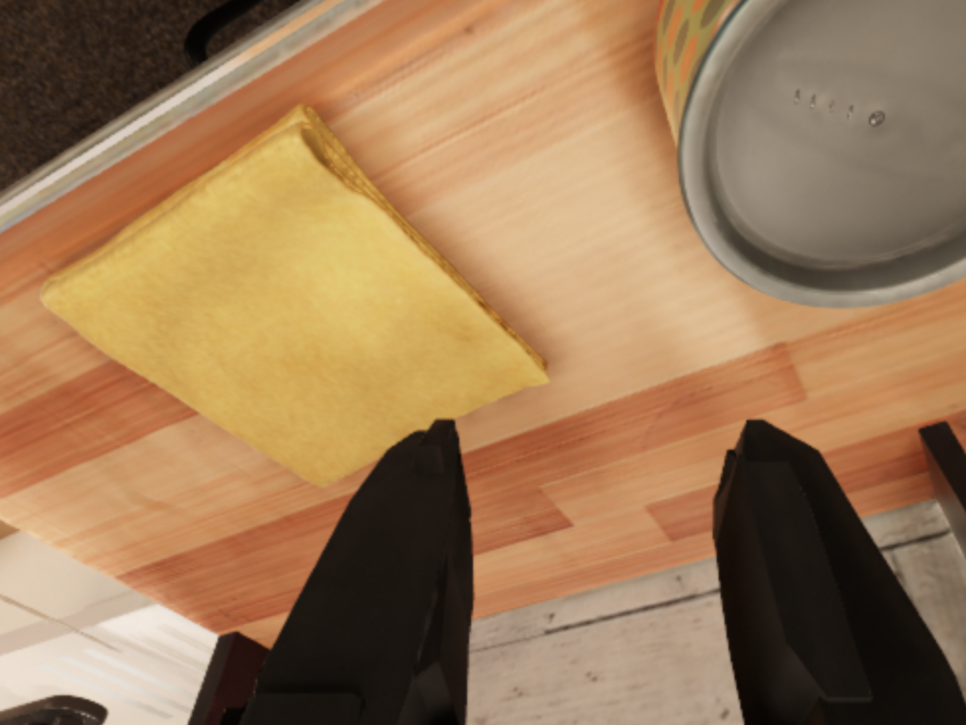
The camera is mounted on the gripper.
Input: How far do I need to slide sideways to line up with the yellow napkin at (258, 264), in inches? A rough figure will do.
Output: That's 3 in left.
Input: gripper has to go right for the surface at (171, 573)? (yes/no)
Output: no
Input: tcp to the yellow napkin along the approach axis, how far
(in inches) A rough figure will do.
Output: Roughly 3 in ahead of the tips.
